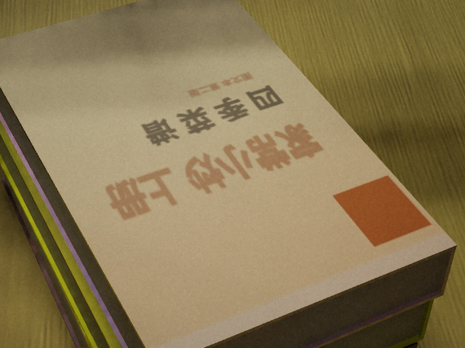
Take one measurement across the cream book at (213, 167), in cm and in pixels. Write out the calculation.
Actual size ≈ 17.2 cm
Edges: (67, 246), (331, 105)
Size in pixels = sqrt((331 - 67)^2 + (246 - 105)^2) = 299 px
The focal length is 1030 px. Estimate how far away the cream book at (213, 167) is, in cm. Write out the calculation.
Depth = focal length * actual size / size in pixels = 1030 * 17.2 / 299 = 59.3 cm
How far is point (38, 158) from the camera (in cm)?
58.3
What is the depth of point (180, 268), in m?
0.511
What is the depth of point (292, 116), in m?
0.595
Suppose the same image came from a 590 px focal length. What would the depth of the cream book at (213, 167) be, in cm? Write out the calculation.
Depth = focal length * actual size / size in pixels = 590 * 17.2 / 299 = 33.9 cm
